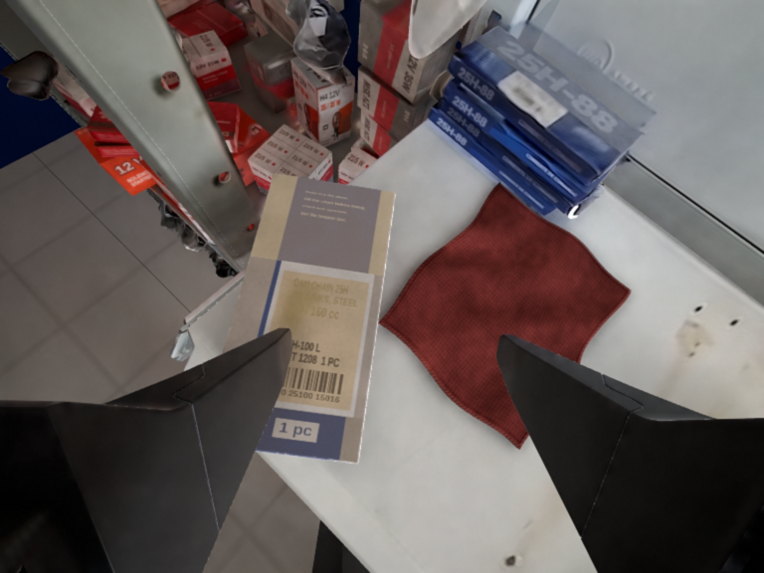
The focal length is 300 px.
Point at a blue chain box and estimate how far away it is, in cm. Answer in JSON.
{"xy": [540, 99], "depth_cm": 20.1}
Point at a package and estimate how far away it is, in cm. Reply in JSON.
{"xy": [314, 53], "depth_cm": 30.9}
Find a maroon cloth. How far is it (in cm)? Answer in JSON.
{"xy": [540, 297], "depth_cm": 21.1}
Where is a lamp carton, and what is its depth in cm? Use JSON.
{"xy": [380, 133], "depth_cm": 36.3}
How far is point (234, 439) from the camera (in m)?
0.073
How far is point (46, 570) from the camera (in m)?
0.038
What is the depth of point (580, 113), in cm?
20.1
